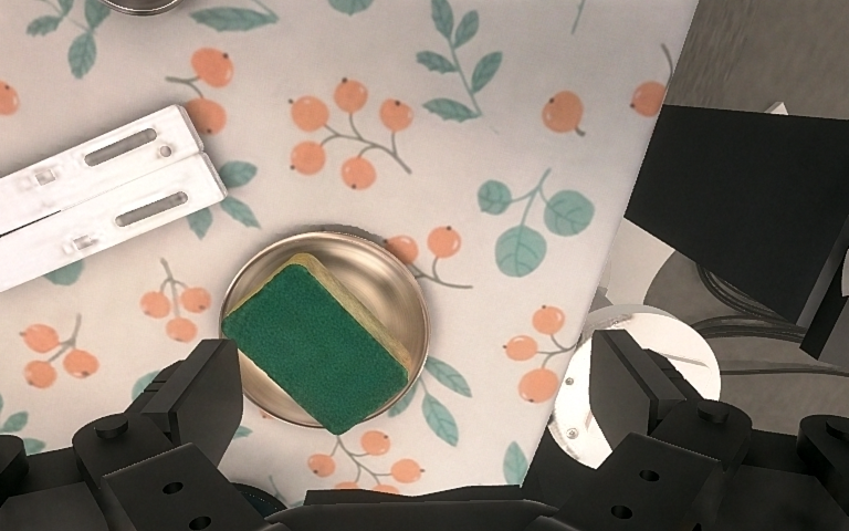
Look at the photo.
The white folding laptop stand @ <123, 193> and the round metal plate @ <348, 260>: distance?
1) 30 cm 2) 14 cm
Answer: 2
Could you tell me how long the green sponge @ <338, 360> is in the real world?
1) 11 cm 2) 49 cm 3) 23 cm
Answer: 1
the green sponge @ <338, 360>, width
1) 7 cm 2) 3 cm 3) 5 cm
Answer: 1
